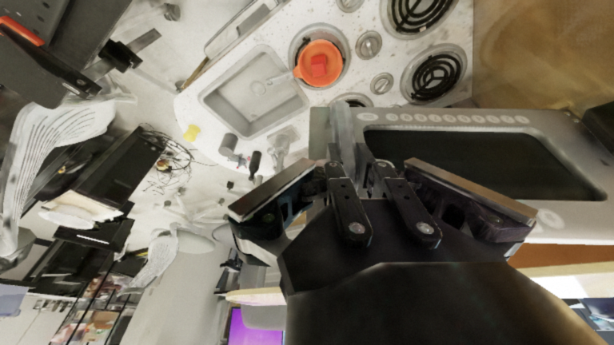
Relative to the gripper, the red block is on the left.
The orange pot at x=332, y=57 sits 13.0 inches from the gripper's fingertips.
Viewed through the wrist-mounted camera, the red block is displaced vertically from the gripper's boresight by 2.1 inches up.
